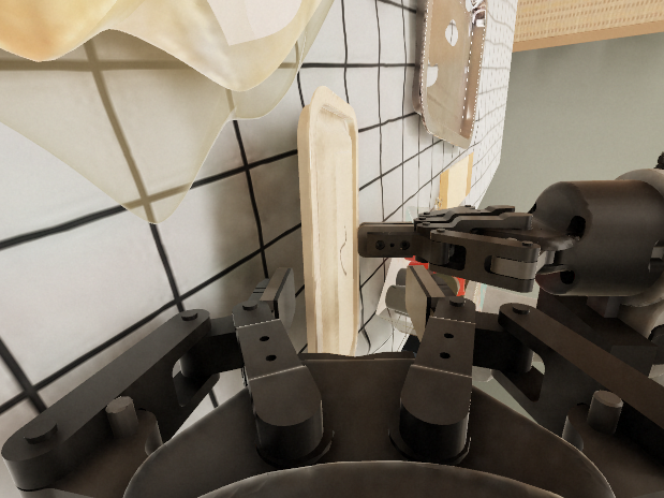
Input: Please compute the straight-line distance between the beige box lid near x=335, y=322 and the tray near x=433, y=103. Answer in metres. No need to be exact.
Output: They're about 0.28 metres apart.
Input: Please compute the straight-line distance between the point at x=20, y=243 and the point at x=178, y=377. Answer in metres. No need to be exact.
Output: They're about 0.06 metres apart.
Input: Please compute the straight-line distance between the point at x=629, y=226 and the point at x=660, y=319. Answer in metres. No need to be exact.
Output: They're about 0.06 metres apart.
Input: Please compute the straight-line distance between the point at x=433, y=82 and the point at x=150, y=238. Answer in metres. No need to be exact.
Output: They're about 0.32 metres apart.
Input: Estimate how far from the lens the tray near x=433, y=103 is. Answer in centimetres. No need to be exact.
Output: I'd say 36 centimetres.
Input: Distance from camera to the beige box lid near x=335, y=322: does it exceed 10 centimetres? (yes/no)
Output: yes
